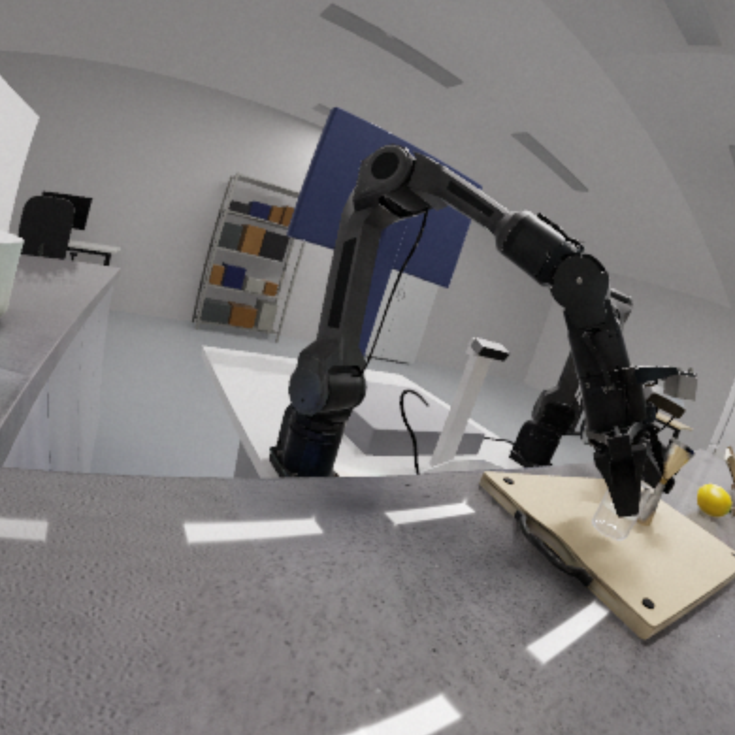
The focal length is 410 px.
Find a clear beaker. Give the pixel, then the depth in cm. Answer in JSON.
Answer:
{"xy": [619, 528], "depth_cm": 32.5}

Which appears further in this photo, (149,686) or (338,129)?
(338,129)

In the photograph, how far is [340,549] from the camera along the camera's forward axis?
281 millimetres

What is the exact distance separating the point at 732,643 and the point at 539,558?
0.779 feet

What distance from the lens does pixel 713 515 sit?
21.86 inches

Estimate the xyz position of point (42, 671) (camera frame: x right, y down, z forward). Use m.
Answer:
(-0.153, 0.131, 0.106)

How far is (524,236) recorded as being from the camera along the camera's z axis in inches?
14.56

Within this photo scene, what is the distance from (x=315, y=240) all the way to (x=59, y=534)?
821mm

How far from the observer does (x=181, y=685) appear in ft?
0.45

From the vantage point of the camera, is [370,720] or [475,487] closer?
[370,720]

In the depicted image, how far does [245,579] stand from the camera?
22.2 cm

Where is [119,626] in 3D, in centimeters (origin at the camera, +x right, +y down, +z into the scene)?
(-13.1, 12.8, 15.3)

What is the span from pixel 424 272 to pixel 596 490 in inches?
29.59

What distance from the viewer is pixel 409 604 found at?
0.24m

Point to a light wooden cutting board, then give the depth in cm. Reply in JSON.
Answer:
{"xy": [649, 570], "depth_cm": 30.9}

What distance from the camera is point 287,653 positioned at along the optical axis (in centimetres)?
17.6

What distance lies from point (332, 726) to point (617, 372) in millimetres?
353

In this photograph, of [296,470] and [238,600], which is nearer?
[238,600]

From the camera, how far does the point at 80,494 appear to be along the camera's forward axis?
0.24 metres
